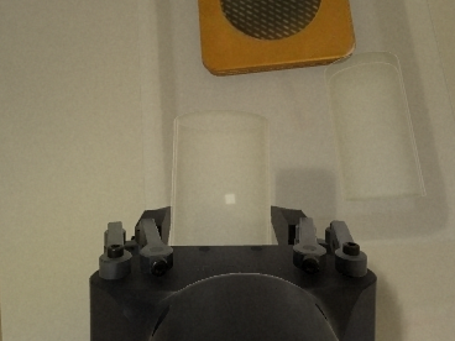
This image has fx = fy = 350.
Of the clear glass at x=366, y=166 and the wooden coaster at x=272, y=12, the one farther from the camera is the wooden coaster.
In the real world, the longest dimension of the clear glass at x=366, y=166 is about 4.6 in.
